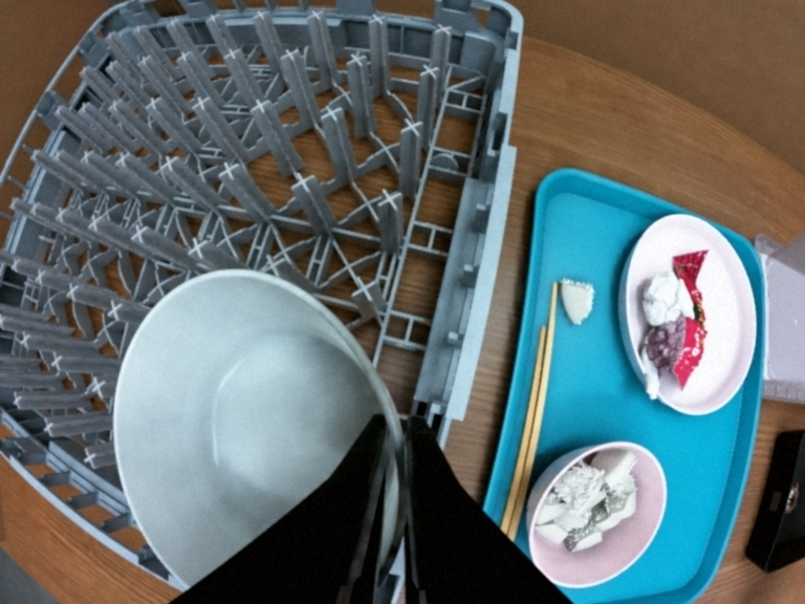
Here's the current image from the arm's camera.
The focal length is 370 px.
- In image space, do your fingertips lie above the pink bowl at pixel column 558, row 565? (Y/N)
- Y.
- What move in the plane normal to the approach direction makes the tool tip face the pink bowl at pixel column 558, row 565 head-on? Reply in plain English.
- The move is 0.12 meters to the right and 0.20 meters down.
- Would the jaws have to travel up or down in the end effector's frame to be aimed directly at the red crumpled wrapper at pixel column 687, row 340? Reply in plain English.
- In the tool frame, pointing straight at the red crumpled wrapper at pixel column 687, row 340 requires the gripper to move down.
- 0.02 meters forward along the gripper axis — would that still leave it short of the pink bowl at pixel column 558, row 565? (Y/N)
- Y
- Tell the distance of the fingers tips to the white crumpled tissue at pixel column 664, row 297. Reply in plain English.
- Roughly 0.26 meters.
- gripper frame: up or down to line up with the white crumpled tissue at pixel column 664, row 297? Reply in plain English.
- In the gripper's own frame, pointing straight at the white crumpled tissue at pixel column 664, row 297 requires the gripper to move down.
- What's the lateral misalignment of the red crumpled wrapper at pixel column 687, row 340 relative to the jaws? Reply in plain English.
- About 0.22 meters to the right.
